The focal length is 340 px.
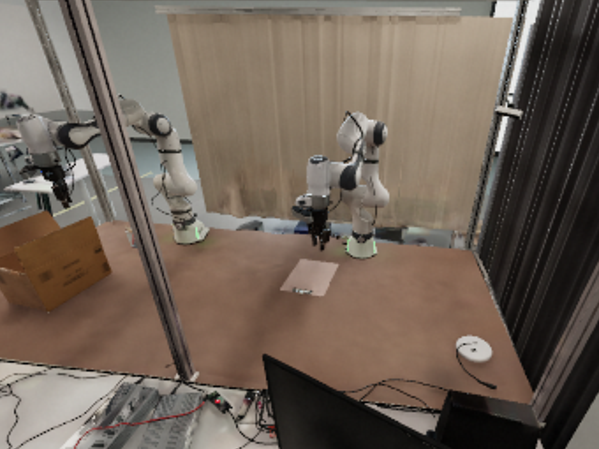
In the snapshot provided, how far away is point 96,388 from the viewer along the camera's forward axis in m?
1.196

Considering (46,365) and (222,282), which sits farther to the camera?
(222,282)

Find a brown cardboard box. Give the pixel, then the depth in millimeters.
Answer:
[20,268], 1723 millimeters

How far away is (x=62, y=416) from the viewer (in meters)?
1.105

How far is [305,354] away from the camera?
1249 millimetres

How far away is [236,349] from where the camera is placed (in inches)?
51.38

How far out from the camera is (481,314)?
1.380 metres

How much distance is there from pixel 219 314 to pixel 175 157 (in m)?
0.916

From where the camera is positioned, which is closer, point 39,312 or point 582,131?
point 582,131

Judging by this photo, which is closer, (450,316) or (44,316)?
(450,316)

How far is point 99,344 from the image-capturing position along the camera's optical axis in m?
1.391

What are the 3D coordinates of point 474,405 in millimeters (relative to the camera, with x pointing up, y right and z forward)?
(-498, 480, 826)

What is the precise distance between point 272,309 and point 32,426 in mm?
840

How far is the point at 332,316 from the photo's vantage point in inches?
56.87

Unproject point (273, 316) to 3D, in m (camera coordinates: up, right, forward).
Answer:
(-0.407, -0.101, 1.473)

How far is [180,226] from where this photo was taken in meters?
2.096

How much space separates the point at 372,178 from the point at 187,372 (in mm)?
1178

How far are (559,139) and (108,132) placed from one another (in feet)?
4.443
